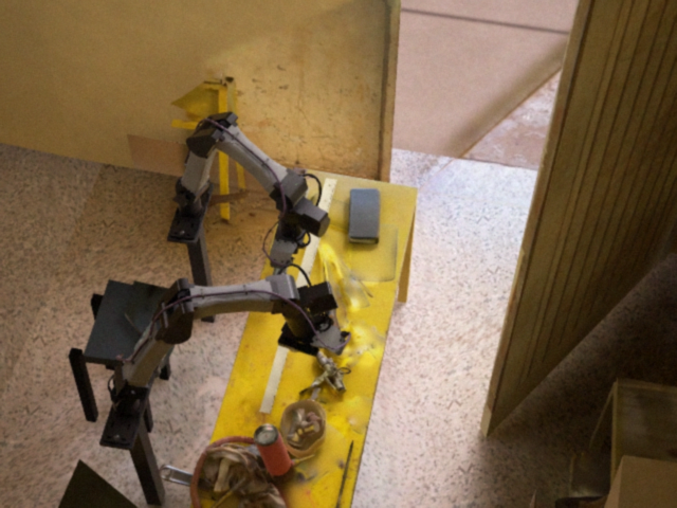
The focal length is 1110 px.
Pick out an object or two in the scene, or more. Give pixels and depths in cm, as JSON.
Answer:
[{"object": "red cylinder", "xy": [268, 437], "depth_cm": 247.7}, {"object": "dark blue-grey case", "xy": [368, 205], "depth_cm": 304.6}, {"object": "long pale metal strip", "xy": [276, 372], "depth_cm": 277.0}, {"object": "metal fitting", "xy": [332, 368], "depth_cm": 275.5}]

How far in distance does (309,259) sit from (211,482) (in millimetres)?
689

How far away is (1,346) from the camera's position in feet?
11.294

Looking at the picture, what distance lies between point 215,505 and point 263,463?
154 millimetres

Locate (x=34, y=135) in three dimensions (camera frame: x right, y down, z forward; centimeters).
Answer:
(-105.6, -40.9, 385.4)

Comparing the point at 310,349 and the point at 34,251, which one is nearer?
the point at 310,349

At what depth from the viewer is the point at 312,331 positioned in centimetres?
258.8

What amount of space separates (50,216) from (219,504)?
1.566 meters

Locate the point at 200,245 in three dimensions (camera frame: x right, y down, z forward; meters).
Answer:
(-0.392, -0.026, 3.157)

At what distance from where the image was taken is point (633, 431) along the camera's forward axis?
2804mm

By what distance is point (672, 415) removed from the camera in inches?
111.94

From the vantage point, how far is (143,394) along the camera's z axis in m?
2.613

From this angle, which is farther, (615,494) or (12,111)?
(12,111)

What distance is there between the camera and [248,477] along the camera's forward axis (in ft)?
8.410

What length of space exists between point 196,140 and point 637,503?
1.308 meters

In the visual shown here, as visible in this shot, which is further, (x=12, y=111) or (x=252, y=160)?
(x=12, y=111)

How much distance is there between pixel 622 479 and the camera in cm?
230.3

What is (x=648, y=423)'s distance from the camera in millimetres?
2822
